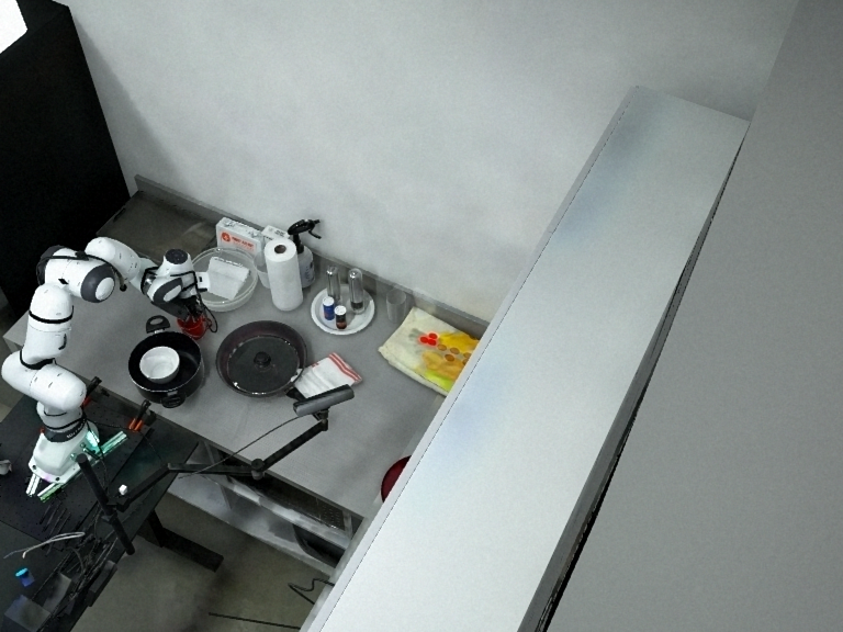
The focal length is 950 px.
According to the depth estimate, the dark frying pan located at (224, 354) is 3.29 m from the camera.
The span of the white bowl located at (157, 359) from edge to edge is 0.14 m.
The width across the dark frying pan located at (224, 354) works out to 0.31 m.
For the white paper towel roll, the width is 0.11 m.
